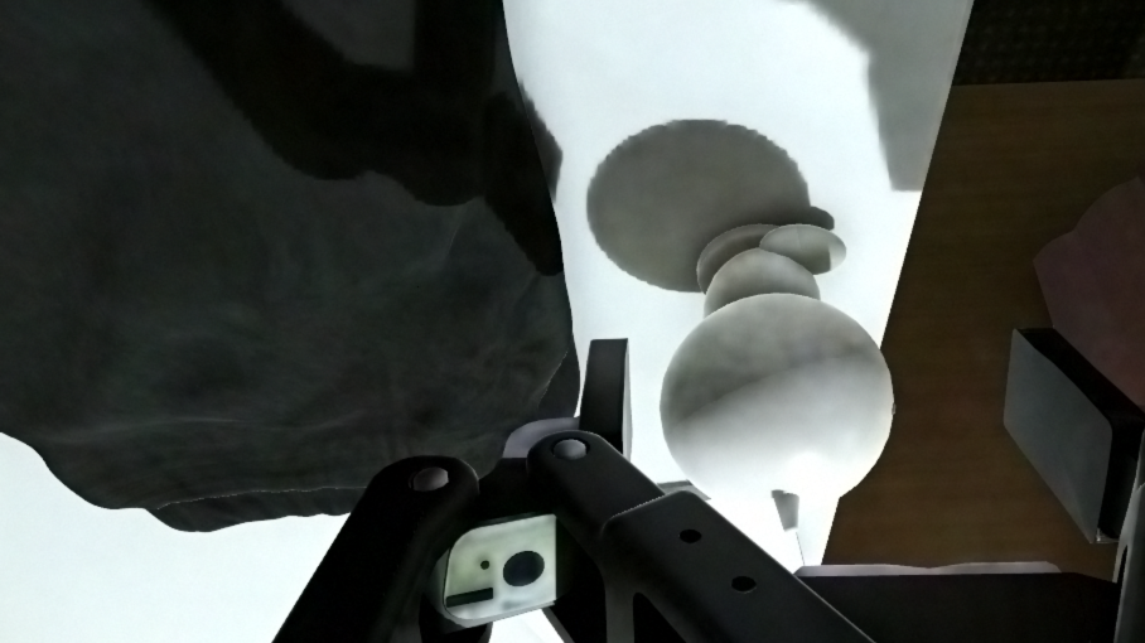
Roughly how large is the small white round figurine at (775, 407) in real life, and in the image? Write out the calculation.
Real size ≈ 6.3 cm
Edges: (744, 512), (828, 230)
Size in pixels = sqrt((828 - 744)^2 + (512 - 230)^2) = 294 px
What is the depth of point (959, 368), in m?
0.678
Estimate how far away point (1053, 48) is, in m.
1.215
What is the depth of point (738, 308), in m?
0.161
